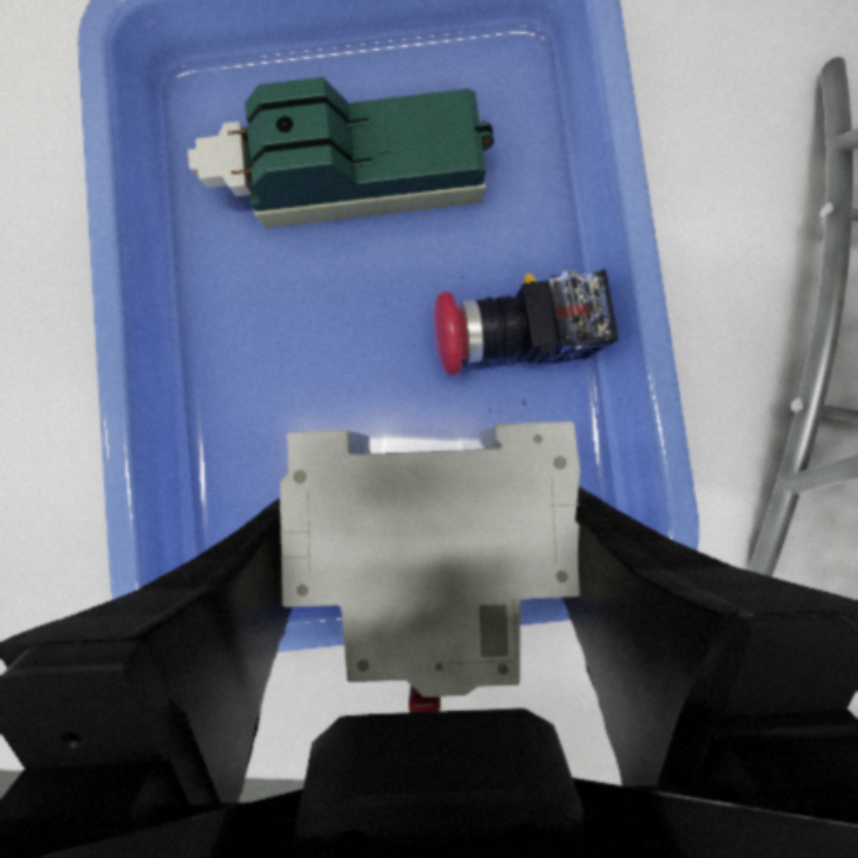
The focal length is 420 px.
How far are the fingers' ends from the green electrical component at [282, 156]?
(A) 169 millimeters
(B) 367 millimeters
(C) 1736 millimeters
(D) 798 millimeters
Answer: A
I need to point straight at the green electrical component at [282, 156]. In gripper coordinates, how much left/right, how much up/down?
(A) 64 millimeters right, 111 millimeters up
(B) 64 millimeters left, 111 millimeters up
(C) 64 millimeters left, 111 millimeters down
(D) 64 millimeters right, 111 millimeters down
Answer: B
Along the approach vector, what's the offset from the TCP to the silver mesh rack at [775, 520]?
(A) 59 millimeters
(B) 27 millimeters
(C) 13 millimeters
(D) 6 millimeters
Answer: A
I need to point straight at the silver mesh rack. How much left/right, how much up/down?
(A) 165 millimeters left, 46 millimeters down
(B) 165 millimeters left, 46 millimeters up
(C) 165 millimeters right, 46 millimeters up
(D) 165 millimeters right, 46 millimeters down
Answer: D
